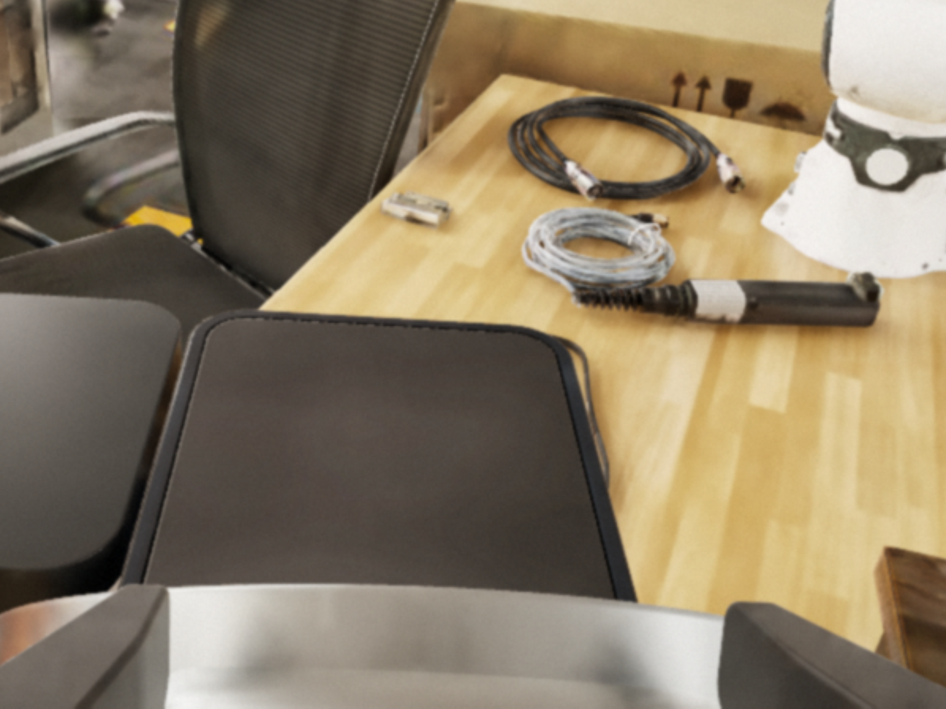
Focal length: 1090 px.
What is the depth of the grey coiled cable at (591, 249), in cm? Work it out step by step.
True size: about 13.8 cm
Endpoints: (530, 249), (673, 249)
Apparent size = 673 - 530 = 143 px
Depth = focal length * true size / apparent size = 1090 * 13.8 / 143 = 105.2 cm
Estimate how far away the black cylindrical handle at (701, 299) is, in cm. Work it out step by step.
True size: about 26.9 cm
Endpoints: (571, 299), (881, 299)
Apparent size = 881 - 571 = 310 px
Depth = focal length * true size / apparent size = 1090 * 26.9 / 310 = 94.6 cm
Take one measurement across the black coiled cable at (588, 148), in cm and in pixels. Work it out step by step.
True size: about 24.8 cm
Endpoints: (509, 148), (717, 148)
Apparent size = 717 - 509 = 208 px
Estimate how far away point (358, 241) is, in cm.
104.8
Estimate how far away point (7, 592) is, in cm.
25.3
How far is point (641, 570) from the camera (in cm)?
68.7
